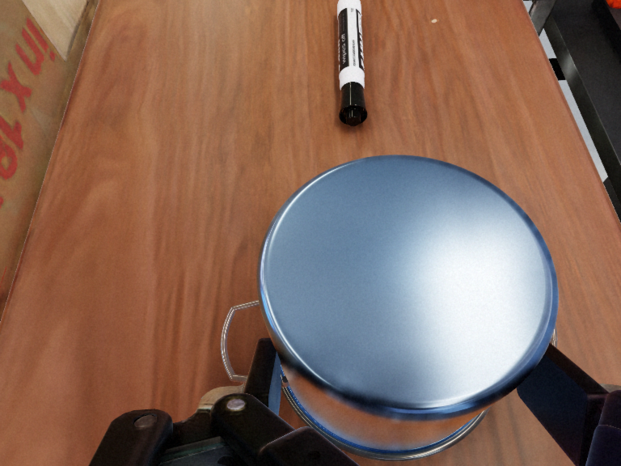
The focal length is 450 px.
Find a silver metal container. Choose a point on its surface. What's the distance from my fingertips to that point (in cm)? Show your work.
Where the fingertips would meet: at (391, 347), depth ≈ 16.6 cm
Silver metal container: at (444, 273), depth ≈ 13.5 cm
Forward = object depth - fingertip depth = 13.5 - 16.6 = -3.1 cm
Right of the fingertips ≈ 1.0 cm
Down from the fingertips ≈ -3.0 cm
Distance = √(forward² + right² + down²) = √((-3.1)² + 1.0² + (-3.0)²) = 4.4 cm
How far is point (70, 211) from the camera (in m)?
0.274
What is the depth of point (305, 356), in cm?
12.4
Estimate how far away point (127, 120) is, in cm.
30.9
